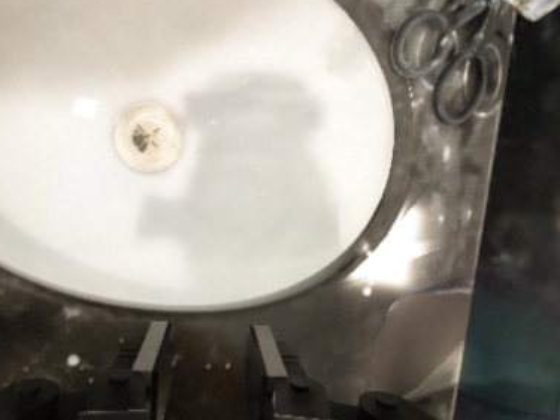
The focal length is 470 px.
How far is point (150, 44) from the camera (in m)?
0.363
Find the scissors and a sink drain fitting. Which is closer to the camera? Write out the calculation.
Scissors: pixel (483, 9), depth ≈ 33.2 cm
Sink drain fitting: pixel (159, 154), depth ≈ 39.1 cm
Depths: 33.2 < 39.1
Answer: scissors
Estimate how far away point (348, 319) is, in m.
0.316
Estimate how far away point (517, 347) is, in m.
0.314
